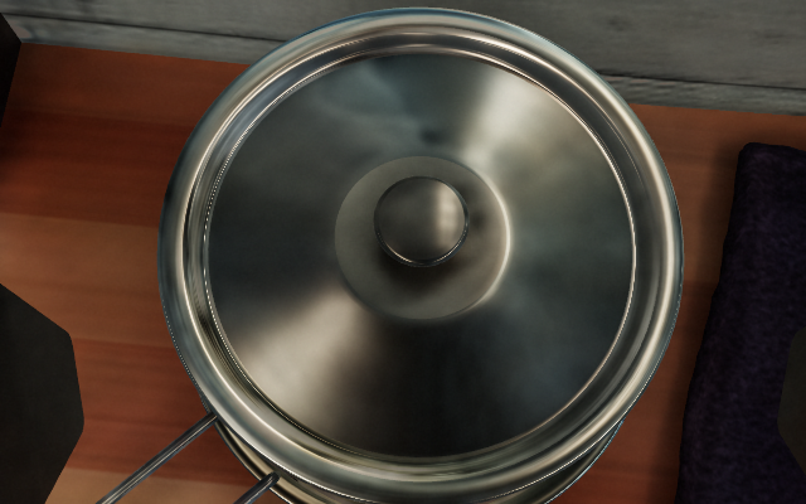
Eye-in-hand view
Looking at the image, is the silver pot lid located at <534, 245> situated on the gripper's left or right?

right

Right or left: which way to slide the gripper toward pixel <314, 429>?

left

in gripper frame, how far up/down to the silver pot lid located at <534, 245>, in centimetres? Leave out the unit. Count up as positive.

-1.6

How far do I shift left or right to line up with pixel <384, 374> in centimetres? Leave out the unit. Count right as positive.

-0.6

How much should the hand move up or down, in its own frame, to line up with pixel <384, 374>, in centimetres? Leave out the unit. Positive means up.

-3.5

